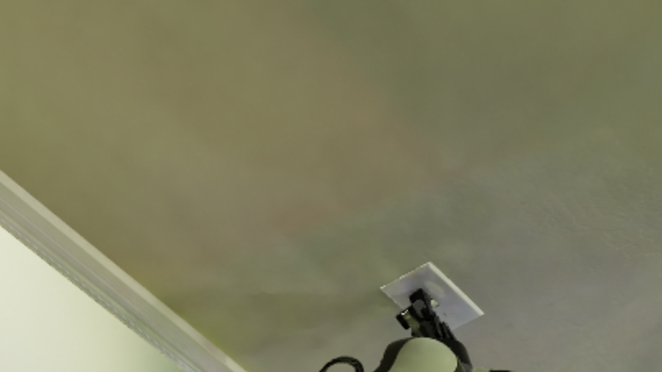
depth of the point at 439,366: 6 ft.
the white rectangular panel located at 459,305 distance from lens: 7 ft.
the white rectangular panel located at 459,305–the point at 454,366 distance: 1 ft.
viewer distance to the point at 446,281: 7 ft.
